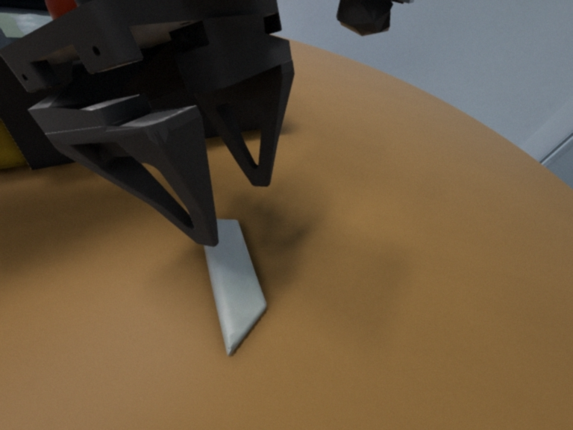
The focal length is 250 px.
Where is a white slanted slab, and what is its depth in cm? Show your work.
Position in the image: (229, 287)
Endpoints: (212, 289), (257, 279)
Size in the image = sqrt((257 - 212)^2 + (289 - 279)^2) = 46 px
Physical size: about 2.9 cm
Distance = focal length * physical size / size in the image = 250 * 2.9 / 46 = 15.8 cm
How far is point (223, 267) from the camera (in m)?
0.172
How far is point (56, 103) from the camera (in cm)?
9.1
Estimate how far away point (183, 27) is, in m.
0.092
